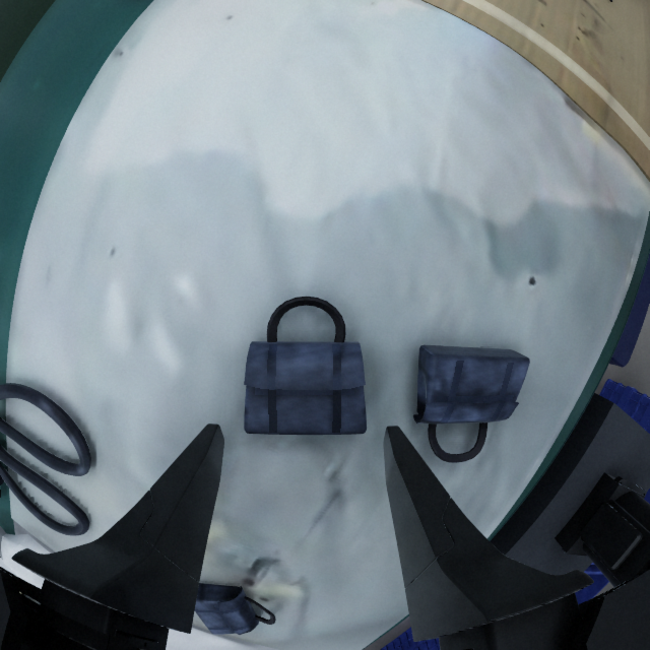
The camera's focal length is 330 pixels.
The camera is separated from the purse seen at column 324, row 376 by 11.5 centimetres.
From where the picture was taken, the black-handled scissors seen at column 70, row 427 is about 12.4 centimetres away.
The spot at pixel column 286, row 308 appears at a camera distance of 12.1 centimetres.
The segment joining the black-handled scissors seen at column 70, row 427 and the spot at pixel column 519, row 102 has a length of 26.5 centimetres.
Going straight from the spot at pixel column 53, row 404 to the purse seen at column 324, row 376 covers 13.6 centimetres.
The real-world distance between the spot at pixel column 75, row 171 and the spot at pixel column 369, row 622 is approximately 31.7 centimetres.
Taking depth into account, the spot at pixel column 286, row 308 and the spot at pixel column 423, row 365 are 5.6 centimetres apart.
